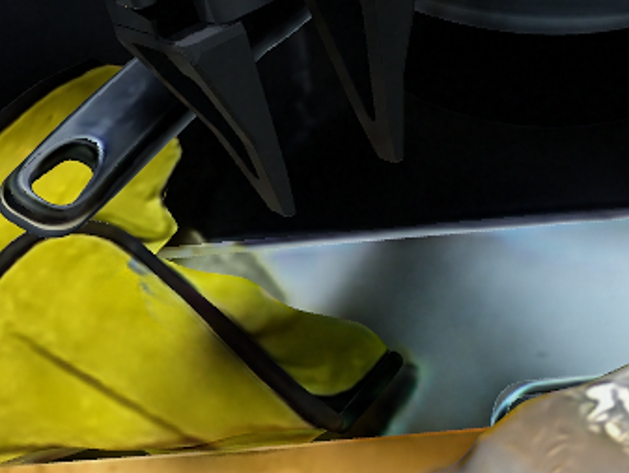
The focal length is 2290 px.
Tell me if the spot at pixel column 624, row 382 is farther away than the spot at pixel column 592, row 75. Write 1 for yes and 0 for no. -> 0
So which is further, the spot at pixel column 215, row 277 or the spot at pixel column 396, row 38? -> The spot at pixel column 215, row 277
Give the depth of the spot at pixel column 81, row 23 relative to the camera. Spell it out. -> Forty-one inches
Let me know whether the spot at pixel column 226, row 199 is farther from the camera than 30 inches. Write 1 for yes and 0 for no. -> 1
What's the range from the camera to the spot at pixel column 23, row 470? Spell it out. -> Thirty-five inches
